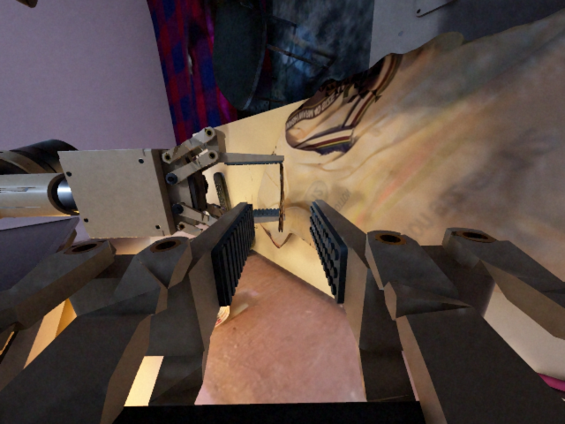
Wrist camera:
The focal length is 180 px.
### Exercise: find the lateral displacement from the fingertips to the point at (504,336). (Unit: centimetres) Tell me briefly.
About 24.4 cm right.

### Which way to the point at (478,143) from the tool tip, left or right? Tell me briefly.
Confirmed: right.

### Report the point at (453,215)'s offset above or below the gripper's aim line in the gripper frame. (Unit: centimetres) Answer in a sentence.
It's 2.1 cm down.

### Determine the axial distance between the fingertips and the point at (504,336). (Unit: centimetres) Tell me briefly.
5.6 cm or so.

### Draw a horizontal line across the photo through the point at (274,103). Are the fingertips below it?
Yes.

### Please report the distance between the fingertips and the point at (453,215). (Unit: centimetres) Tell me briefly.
18.3 cm from the fingertips.

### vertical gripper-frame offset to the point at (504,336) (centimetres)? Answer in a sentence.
It's 15.5 cm down.

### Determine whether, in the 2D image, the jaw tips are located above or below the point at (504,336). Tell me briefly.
The jaw tips appear above the point at (504,336) in the 2D image.

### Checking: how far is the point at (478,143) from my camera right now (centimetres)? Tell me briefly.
About 16.7 cm from the camera.

